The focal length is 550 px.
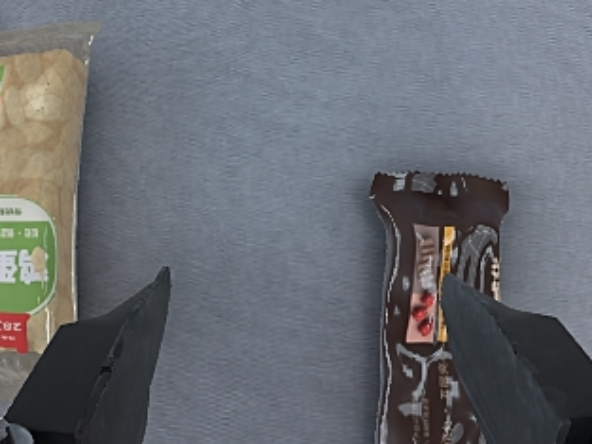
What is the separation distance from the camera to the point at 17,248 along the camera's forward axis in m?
0.168

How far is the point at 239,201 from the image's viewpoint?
0.202 m

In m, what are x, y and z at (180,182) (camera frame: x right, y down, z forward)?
(-0.044, -0.015, 0.204)

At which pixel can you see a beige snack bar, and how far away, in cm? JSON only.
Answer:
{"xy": [2, 335], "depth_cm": 16.4}

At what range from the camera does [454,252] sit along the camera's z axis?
0.587 ft

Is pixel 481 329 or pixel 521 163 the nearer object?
pixel 481 329

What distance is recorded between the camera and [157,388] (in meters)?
0.191

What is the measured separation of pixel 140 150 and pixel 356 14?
10.3 centimetres

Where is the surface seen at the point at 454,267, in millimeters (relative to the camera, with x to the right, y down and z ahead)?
(53, 15, 178)

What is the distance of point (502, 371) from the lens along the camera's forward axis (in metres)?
0.081

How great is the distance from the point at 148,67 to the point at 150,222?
2.51 inches

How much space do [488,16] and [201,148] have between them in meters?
0.134

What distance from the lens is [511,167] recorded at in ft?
0.669

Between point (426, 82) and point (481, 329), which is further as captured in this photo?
point (426, 82)

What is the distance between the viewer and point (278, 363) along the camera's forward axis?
7.57 inches

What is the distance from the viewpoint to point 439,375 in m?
0.175

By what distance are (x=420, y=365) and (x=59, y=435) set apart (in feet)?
0.453
